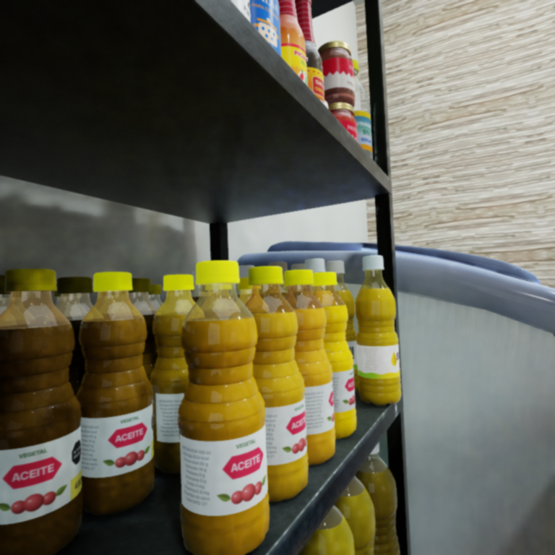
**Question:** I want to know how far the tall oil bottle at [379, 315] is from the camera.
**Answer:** 54.5cm

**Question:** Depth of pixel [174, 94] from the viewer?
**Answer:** 30.1cm

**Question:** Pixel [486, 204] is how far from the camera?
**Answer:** 189.3cm

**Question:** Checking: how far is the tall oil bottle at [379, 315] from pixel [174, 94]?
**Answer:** 39.8cm

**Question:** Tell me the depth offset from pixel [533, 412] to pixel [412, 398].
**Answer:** 8.9cm

